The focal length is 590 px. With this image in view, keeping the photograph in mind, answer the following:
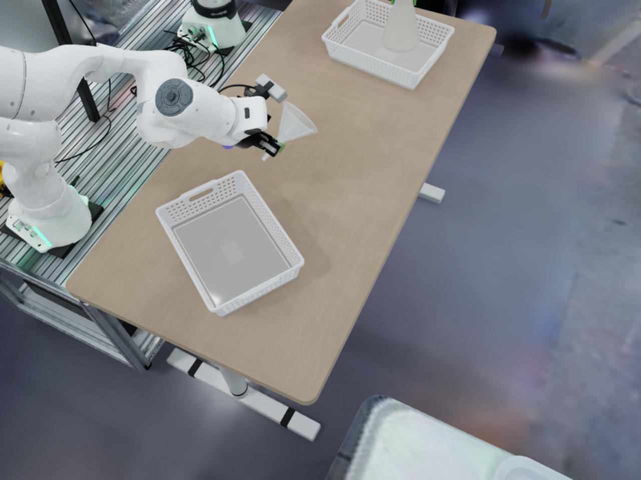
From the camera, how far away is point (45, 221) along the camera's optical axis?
142.5cm

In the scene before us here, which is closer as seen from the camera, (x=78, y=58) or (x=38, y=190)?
(x=78, y=58)

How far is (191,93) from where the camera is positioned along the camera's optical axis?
1.017 m

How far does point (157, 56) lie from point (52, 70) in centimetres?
20.4

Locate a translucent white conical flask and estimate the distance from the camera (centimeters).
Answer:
[407, 31], 148.2 centimeters

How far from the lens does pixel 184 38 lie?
1.918 m

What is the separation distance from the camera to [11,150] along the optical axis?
1.207 m

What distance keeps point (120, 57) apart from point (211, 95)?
17.3 centimetres

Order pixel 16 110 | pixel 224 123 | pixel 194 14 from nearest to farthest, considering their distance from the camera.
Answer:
1. pixel 16 110
2. pixel 224 123
3. pixel 194 14

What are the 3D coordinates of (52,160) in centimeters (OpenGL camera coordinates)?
(-57.4, 17.0, -127.2)

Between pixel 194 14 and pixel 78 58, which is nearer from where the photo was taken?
pixel 78 58

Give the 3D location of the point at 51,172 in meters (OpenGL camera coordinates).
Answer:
(-0.610, 0.154, -1.346)

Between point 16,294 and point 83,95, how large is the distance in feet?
2.392

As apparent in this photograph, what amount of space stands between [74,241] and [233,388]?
625mm

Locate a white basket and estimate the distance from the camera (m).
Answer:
[232,227], 1.364 m

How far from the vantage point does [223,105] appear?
3.538 ft

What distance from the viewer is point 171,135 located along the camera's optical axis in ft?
3.545

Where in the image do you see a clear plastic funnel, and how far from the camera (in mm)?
(298, 122), 1295 mm

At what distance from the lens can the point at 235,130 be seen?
112.4 centimetres

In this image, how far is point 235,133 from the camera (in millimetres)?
1125
